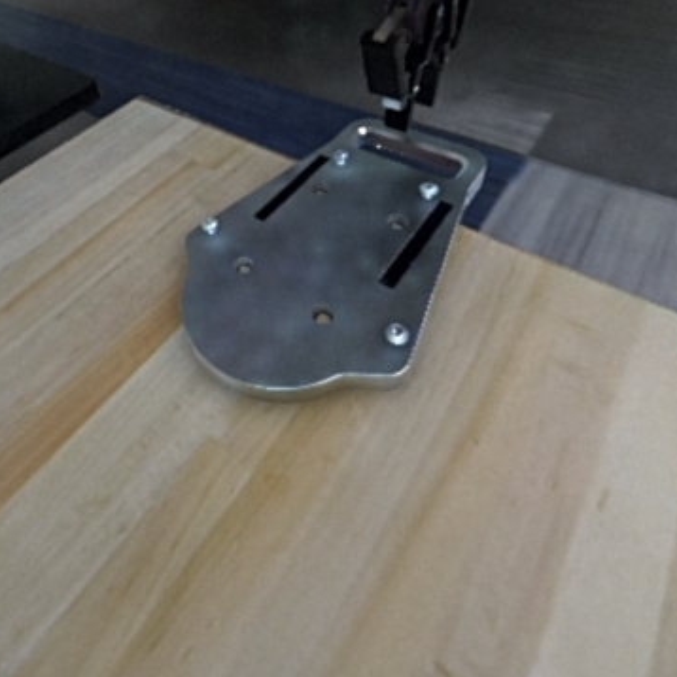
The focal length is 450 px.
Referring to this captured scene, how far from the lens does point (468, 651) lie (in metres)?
0.261

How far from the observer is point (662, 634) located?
27.1 centimetres

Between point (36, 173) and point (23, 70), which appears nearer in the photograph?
point (36, 173)

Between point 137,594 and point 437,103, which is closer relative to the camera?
point 137,594

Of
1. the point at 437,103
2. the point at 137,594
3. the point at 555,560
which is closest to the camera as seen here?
the point at 137,594

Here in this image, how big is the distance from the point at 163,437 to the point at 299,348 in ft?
0.321

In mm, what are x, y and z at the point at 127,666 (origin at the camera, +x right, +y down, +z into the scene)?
(-102, 136, 245)

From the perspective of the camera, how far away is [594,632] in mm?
268

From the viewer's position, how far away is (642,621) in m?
0.272

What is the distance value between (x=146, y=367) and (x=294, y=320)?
106 millimetres

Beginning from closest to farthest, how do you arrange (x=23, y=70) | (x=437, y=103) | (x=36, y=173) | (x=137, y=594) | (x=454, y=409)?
(x=137, y=594) < (x=454, y=409) < (x=36, y=173) < (x=23, y=70) < (x=437, y=103)

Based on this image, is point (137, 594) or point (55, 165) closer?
point (137, 594)

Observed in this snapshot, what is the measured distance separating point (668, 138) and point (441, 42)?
1581mm

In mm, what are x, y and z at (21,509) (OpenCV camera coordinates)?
(-183, 89, 266)

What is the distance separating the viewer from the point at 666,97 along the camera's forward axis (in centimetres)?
165.8

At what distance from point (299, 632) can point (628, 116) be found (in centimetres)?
189.2

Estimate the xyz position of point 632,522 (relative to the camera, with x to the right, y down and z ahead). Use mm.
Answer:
(127, 69, 289)

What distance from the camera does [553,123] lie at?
158.6 cm

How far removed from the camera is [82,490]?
27.3cm

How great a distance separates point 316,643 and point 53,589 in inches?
5.12

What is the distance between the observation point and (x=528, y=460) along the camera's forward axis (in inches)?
11.75

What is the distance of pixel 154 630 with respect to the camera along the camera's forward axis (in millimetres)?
251

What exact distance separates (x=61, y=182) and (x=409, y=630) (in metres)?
0.434
